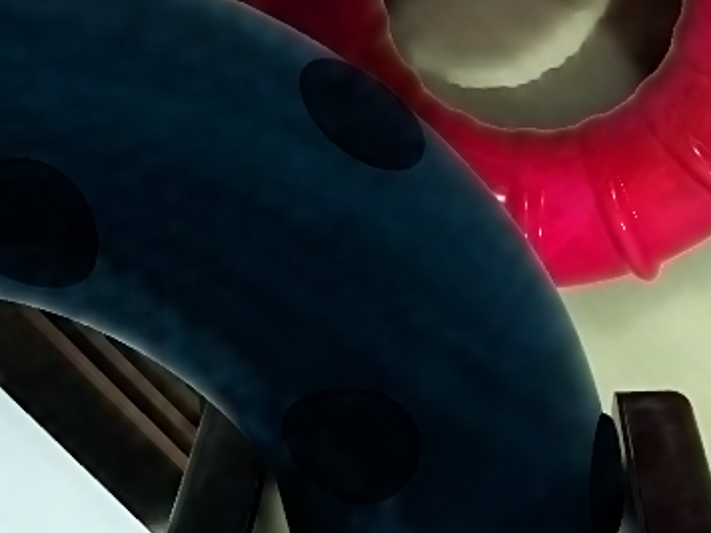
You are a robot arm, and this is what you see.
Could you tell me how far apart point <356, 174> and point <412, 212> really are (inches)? 0.2
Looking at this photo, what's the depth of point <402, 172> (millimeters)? 121
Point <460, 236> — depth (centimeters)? 12.2
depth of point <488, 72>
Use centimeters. 27.2
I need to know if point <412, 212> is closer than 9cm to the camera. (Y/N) N
